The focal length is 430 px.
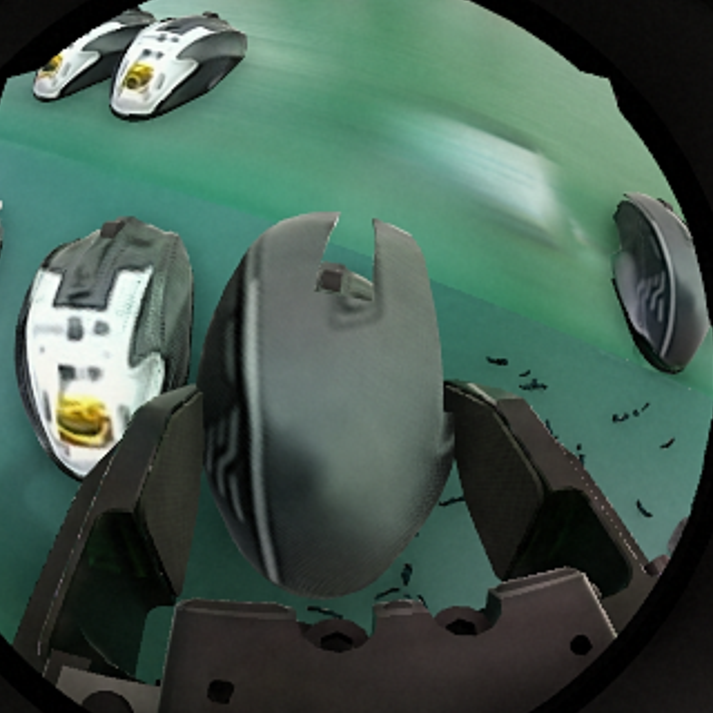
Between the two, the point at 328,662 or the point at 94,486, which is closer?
the point at 328,662

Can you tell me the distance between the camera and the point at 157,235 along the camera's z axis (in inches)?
6.87

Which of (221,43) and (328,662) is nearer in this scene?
(328,662)

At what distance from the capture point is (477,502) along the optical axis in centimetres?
8.8

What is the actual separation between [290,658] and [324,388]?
0.068 m

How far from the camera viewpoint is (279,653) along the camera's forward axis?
0.026 m

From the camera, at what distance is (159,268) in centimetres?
15.6

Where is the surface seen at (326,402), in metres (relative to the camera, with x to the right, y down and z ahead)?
(-0.006, 0.010, 0.091)

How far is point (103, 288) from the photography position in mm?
141

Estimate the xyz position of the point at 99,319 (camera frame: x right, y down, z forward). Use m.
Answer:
(-0.092, -0.011, 0.137)

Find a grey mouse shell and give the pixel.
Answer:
[313,426]

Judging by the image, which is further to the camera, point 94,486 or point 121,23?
point 121,23

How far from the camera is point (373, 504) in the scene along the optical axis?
9.0 centimetres

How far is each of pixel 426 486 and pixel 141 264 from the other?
13.4 centimetres

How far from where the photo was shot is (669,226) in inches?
7.81

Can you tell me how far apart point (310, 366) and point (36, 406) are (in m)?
0.120

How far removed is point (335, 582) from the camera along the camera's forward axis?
0.313ft

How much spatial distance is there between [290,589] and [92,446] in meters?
0.092
